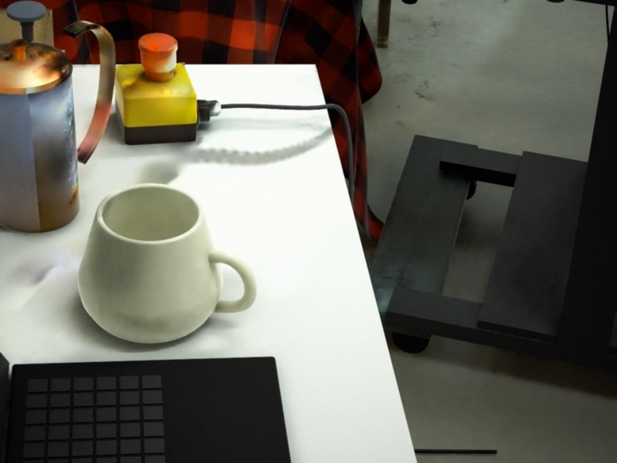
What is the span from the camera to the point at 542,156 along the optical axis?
8.617 ft

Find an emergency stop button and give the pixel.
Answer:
(153, 87)

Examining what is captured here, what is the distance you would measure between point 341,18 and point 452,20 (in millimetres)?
1258

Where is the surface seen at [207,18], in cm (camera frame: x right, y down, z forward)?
(-14.5, -30.5, 196.8)

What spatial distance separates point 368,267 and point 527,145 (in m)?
0.58

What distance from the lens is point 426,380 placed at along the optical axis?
2.26 m

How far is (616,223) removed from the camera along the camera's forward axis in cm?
203.8

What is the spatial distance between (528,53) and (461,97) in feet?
0.95

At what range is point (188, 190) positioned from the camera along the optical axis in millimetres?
1342

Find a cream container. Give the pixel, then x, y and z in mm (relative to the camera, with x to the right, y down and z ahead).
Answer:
(143, 270), at (-133, 32, 1104)

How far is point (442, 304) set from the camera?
7.439 feet

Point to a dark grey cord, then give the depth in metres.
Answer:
(331, 106), 1.464 metres

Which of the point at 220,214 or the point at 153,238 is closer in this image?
the point at 153,238

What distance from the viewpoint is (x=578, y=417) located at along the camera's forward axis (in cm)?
221.3

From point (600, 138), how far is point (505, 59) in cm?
127.2

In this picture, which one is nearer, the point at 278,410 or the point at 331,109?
the point at 278,410

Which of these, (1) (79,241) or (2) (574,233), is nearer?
(1) (79,241)

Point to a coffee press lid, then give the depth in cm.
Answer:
(20, 55), 118.5 cm

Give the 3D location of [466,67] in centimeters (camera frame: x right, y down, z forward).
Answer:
(36.4, -38.0, 316.7)

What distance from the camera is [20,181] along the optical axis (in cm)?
122.8

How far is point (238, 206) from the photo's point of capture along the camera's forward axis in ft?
4.35
